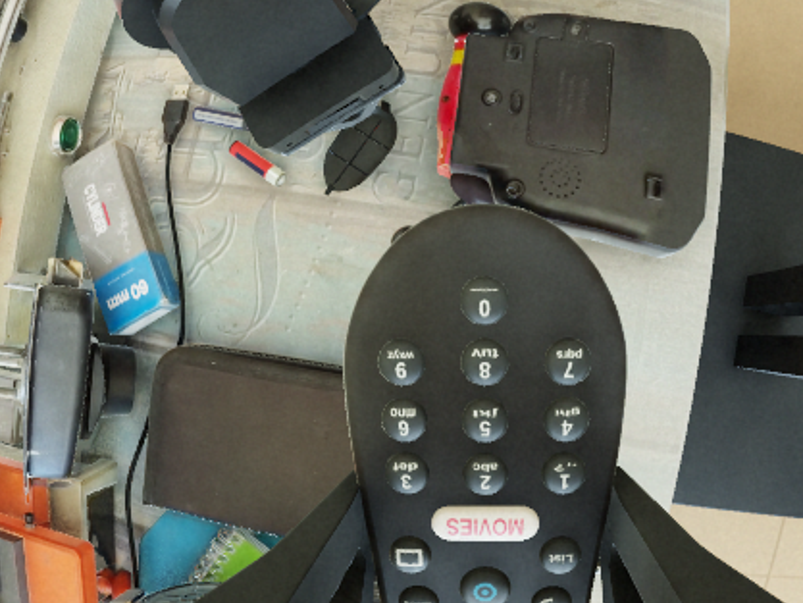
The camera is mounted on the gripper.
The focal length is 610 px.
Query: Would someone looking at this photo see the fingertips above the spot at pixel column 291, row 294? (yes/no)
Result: no
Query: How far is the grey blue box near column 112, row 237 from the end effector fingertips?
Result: 0.336 m
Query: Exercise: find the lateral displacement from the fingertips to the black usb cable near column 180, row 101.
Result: 0.203 m to the left
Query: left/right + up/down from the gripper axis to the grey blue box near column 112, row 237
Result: 0.234 m to the left; 0.036 m down
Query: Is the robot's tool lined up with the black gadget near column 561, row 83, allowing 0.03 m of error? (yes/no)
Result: no
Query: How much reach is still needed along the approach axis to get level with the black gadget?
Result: 0.260 m
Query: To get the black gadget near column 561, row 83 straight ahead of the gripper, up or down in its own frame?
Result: up
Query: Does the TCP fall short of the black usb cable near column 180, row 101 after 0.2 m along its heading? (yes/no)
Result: yes
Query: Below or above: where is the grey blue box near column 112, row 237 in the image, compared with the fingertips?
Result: above
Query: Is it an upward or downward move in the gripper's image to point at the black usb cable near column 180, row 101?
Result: up
